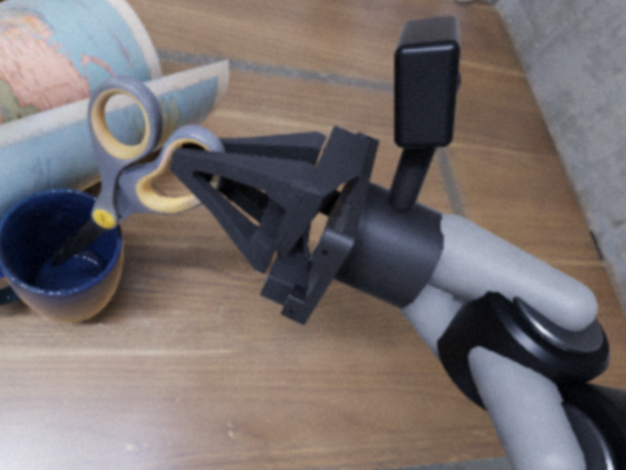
dist the scissors @ (122, 200) to the surface at (235, 98): 12.3 inches
the surface at (136, 48)/the scissors @ (122, 200) farther from lens: the surface at (136, 48)
3D distance between the surface at (136, 48) and the surface at (116, 441): 13.3 inches
camera-to-surface at (577, 316) distance: 7.9 inches
measured depth of the surface at (575, 422): 7.4 inches
the surface at (322, 197) distance from lens: 8.2 inches
shallower of the surface at (235, 98) and the surface at (116, 441): the surface at (116, 441)
